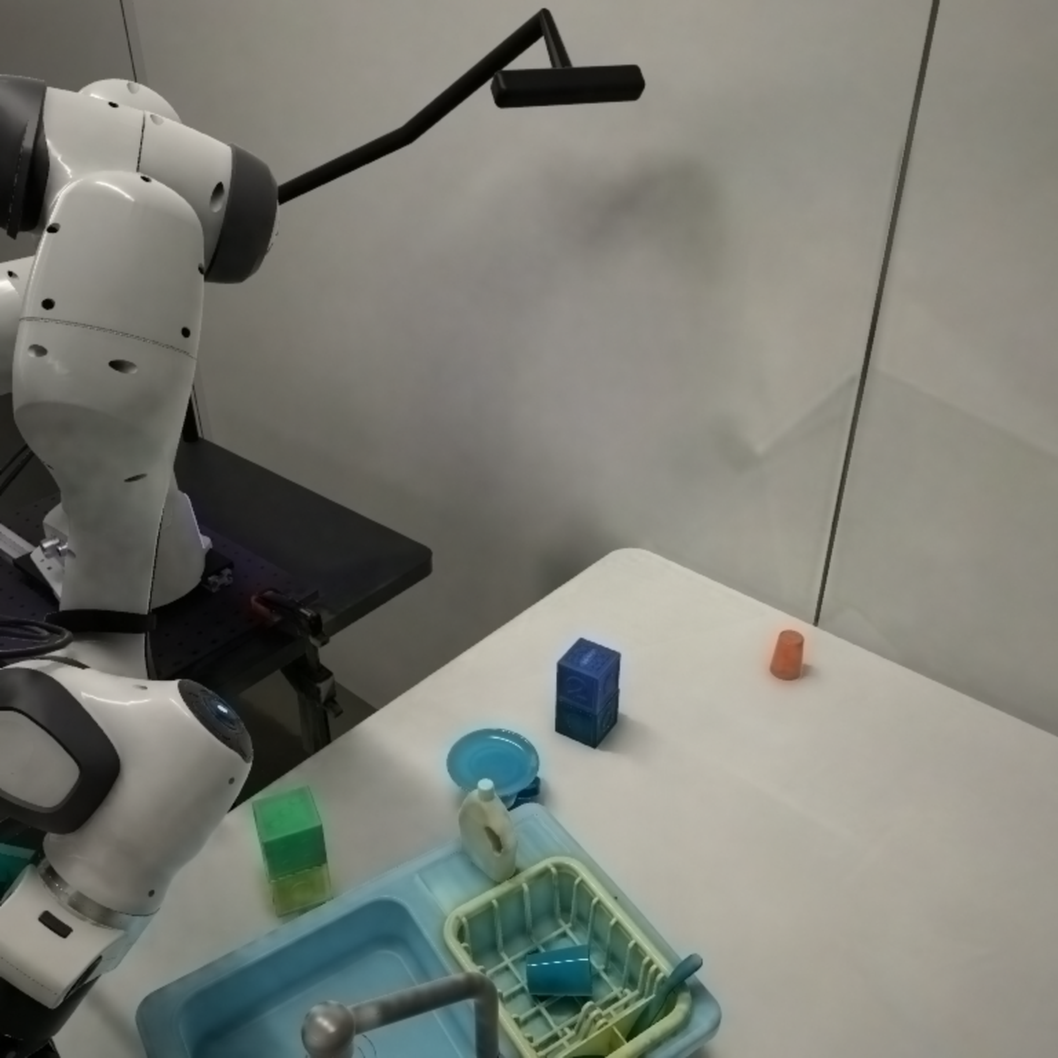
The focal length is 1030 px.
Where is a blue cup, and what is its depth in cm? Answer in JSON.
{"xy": [557, 978], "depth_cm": 85.4}
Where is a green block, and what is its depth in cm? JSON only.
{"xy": [289, 841], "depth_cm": 94.5}
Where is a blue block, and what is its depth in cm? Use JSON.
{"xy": [575, 682], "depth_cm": 114.9}
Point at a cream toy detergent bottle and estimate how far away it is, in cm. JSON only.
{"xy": [489, 842], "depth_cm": 88.7}
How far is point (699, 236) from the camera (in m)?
1.260
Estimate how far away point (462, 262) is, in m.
1.554
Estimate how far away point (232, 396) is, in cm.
218.0
